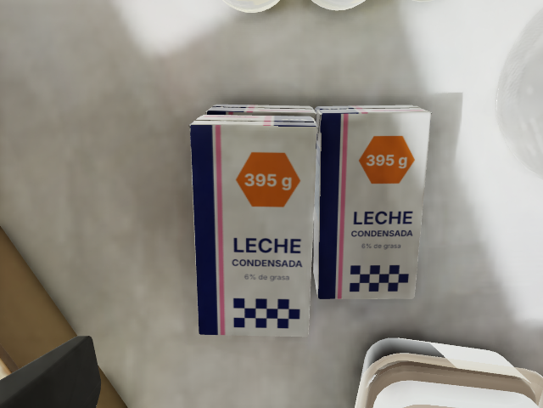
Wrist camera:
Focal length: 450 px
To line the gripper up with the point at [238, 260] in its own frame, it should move 3.0 centimetres left and 5.6 centimetres down.
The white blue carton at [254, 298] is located 15.3 centimetres from the end effector's fingertips.
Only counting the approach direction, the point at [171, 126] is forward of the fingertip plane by 21.7 centimetres.
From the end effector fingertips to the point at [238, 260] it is 14.7 centimetres.
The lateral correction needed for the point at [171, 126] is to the left.
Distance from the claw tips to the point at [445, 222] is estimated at 24.3 centimetres.
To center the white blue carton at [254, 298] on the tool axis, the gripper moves 2.2 centimetres left and 7.9 centimetres down.
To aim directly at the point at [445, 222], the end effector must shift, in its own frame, down.
